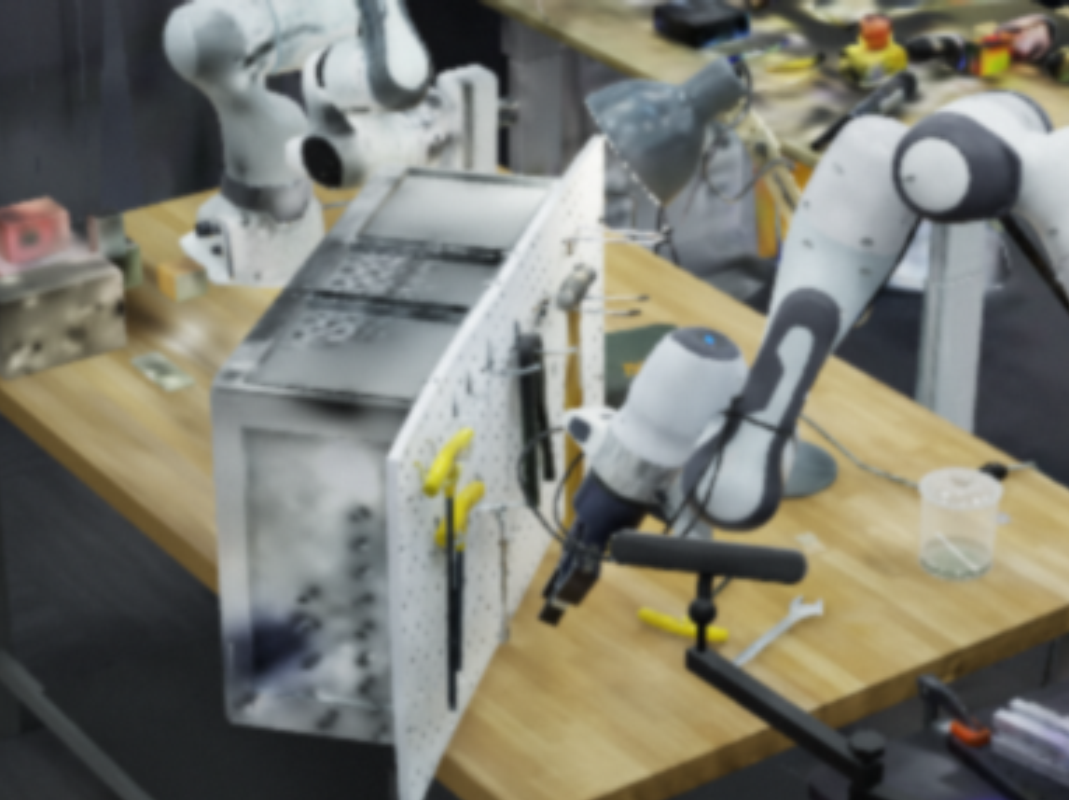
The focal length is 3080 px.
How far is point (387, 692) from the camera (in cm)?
311.3
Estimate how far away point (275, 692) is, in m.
3.14
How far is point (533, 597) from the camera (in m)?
3.40
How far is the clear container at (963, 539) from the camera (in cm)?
342.2
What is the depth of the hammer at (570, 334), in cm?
346.5
